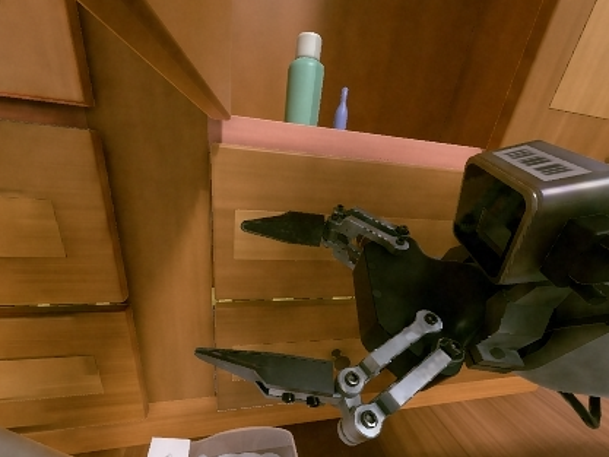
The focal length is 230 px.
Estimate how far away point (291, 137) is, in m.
0.272
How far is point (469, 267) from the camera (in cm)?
12.0
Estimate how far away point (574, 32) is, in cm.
26.4
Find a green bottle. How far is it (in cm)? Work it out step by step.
Pixel: (308, 72)
Edge pixels: (287, 76), (322, 80)
Size in the image = sqrt((322 - 287)^2 + (80 - 76)^2) = 35 px
Actual size ≈ 6.0 cm
Distance from the camera = focal length * actual size / size in the image = 230 * 6.0 / 35 = 39.4 cm
